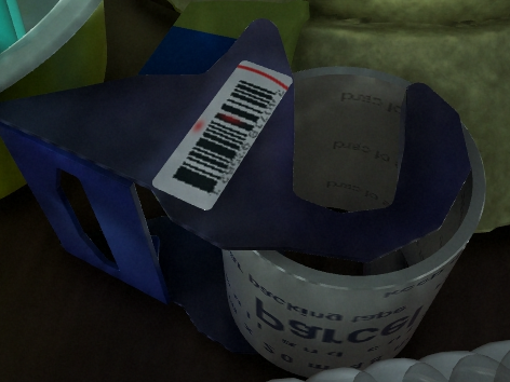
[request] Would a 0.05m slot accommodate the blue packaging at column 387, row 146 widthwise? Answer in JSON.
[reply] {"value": false}
